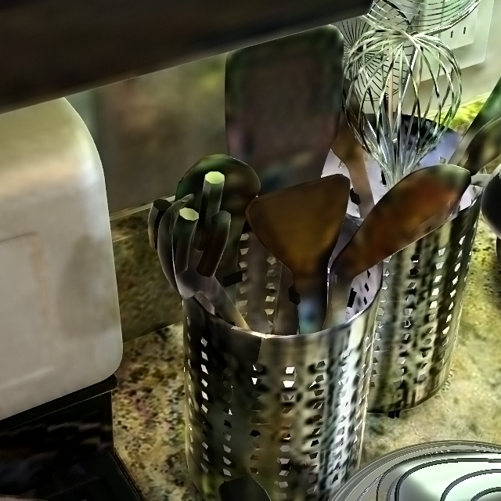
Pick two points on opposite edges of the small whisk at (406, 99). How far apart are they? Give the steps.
Actual span ≈ 8.3 cm
Edges: (365, 32), (435, 145)
Apparent span = √((435 - 365)² + (145 - 32)²) = 133 px
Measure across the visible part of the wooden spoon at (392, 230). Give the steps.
Actual span ≈ 10.9 cm
Edges: (328, 295), (457, 166)
Apparent span = √((457 - 328)² + (295 - 166)²) = 182 px
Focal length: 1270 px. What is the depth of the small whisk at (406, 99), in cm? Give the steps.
Distance = focal length × actual span / apparent span = 1270 × 8.3 / 133 = 79.3 cm
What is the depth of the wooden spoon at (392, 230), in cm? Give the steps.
Distance = focal length × actual span / apparent span = 1270 × 10.9 / 182 = 76.1 cm
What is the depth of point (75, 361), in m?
0.735
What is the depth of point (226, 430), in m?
0.773
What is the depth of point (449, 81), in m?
0.735
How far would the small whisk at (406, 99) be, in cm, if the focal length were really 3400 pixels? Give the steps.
Distance = focal length × actual span / apparent span = 3400 × 8.3 / 133 = 212.2 cm
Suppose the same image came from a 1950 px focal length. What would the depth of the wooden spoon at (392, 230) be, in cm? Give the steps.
Distance = focal length × actual span / apparent span = 1950 × 10.9 / 182 = 116.8 cm
